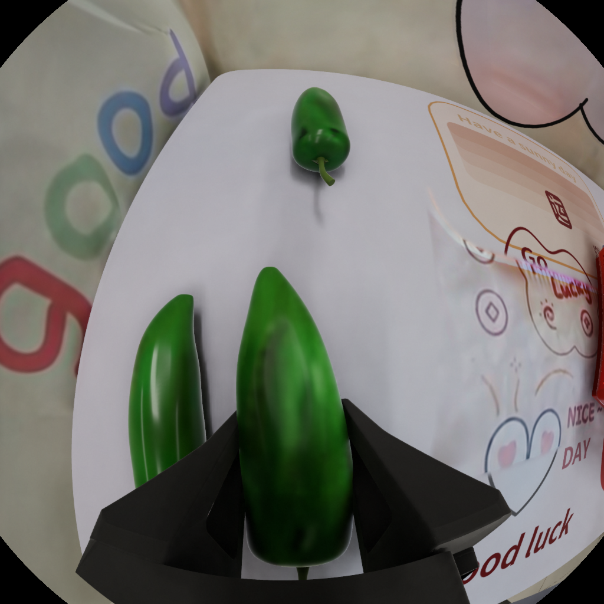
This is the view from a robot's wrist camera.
The side offset from the fingertips to the green pepper at (158,368) works out to 6 cm left.
Pointing the TCP at the green pepper at (158,368) means moving it in the image up.
From the look of it, the green pepper at (158,368) is 10 cm from the camera.
